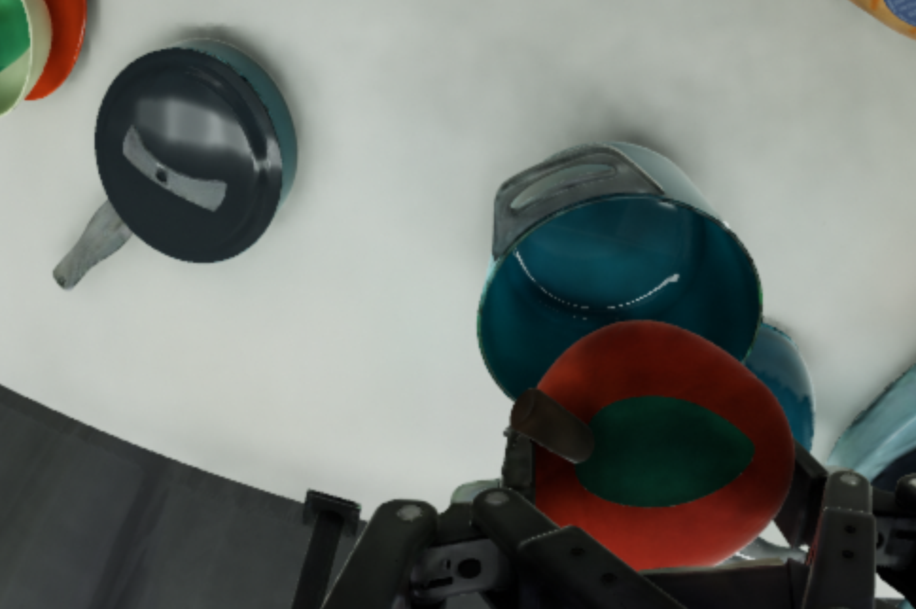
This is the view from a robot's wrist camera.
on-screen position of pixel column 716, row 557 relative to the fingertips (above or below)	Below
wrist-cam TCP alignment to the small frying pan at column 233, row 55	Left: 170 mm, up: 147 mm
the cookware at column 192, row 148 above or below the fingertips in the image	Above
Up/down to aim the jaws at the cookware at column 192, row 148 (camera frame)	Up
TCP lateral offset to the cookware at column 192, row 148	Left: 190 mm
